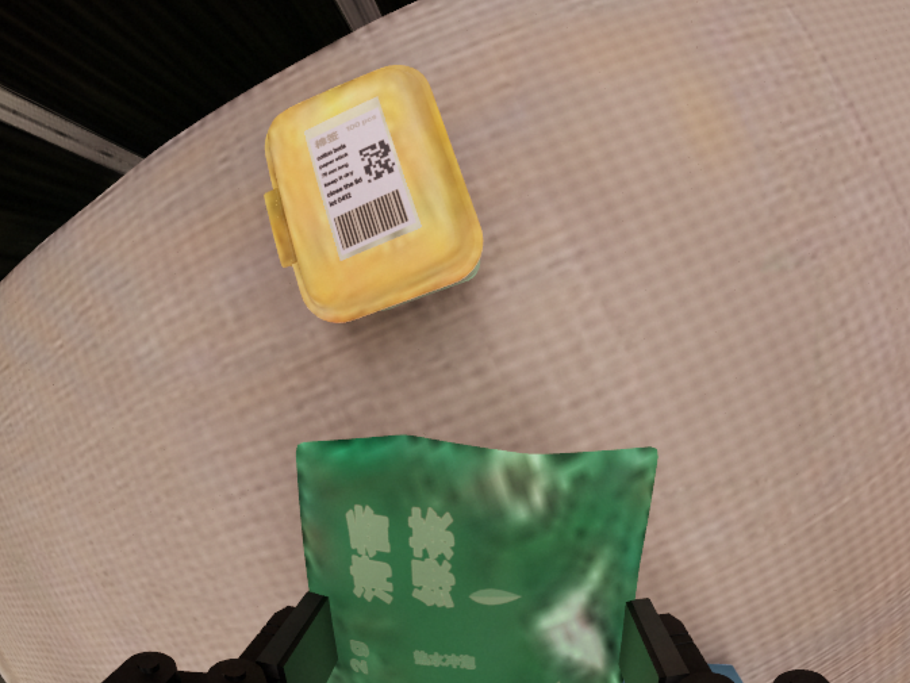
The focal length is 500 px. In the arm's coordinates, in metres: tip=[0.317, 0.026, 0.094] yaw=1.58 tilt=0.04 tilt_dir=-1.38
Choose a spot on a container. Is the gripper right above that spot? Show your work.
Container: pixel (371, 240)
Going straight down, the gripper lands at: (496, 492)
Offset right in the image ~ -0.038 m
Offset up in the image ~ 0.110 m
Image right, in the arm's axes = (cos(yaw), sin(yaw)) = (cos(1.58), sin(1.58)) = (-0.009, 1.000)
Image up, in the arm's axes = (-sin(yaw), cos(yaw)) = (-1.000, -0.009)
Move = offset right * image right + offset up * image up = -0.038 * (-0.009, 1.000) + 0.110 * (-1.000, -0.009) = (-0.110, -0.039) m
Target = tip + move = (0.317, 0.026) + (-0.110, -0.039) = (0.207, -0.013) m
Distance to move = sqrt((-0.110)**2 + (-0.039)**2) = 0.117 m
Lined up (within 0.02 m)? 0.117 >= 0.02, so no
